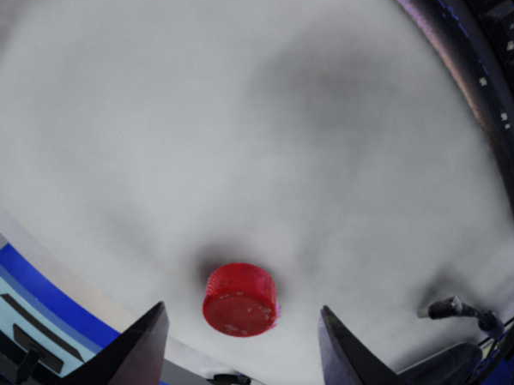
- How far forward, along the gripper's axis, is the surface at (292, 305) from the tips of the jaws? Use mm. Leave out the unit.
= 16
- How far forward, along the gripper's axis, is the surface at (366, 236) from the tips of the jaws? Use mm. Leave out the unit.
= 14
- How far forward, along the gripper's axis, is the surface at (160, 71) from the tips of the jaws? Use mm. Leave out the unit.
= 13
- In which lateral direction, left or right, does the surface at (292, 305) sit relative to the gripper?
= right
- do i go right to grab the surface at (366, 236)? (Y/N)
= Y
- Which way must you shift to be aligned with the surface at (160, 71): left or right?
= left
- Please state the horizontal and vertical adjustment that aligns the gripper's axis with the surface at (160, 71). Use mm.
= left: 24; up: 95
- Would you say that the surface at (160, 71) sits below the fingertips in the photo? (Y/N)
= N
